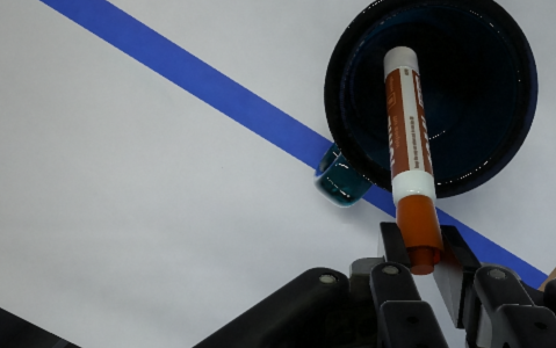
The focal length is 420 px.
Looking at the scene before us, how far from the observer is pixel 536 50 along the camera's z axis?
26.5 cm

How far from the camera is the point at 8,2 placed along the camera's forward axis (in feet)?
1.027

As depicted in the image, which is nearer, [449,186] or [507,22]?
[507,22]

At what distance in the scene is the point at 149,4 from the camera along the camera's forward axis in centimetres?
29.8

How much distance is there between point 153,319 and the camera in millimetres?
366

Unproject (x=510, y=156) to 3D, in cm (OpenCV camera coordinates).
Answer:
(11.6, -0.9, 19.7)

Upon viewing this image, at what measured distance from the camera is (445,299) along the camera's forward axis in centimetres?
14.3

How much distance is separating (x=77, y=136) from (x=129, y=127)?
0.128 feet

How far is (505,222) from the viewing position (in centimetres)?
29.9

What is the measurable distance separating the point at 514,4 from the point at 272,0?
0.160 meters

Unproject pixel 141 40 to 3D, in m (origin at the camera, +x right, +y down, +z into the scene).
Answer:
(-0.090, -0.091, 0.306)

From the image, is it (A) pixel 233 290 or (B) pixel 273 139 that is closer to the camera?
(B) pixel 273 139

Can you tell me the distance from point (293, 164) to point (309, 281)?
20.1 cm

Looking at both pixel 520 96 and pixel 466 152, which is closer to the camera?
pixel 520 96

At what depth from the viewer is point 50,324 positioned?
1.249 ft

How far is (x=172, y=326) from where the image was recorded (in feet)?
1.199

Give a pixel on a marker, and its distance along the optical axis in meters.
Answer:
(410,181), 0.161 meters

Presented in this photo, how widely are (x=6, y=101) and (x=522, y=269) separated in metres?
0.400
